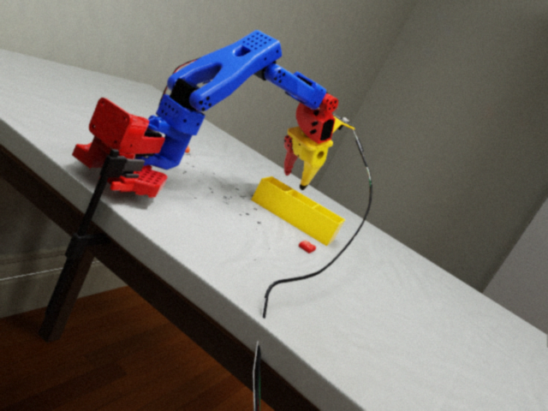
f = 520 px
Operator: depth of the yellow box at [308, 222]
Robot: Roughly 0.813 m.
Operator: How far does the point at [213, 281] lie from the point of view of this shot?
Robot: It's roughly 0.531 m from the lens.
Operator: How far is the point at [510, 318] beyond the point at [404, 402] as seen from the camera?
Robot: Just about 0.442 m.
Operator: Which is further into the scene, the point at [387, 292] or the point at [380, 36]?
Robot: The point at [380, 36] sits farther back.
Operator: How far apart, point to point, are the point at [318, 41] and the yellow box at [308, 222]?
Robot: I get 1.447 m.
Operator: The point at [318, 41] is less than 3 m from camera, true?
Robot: yes
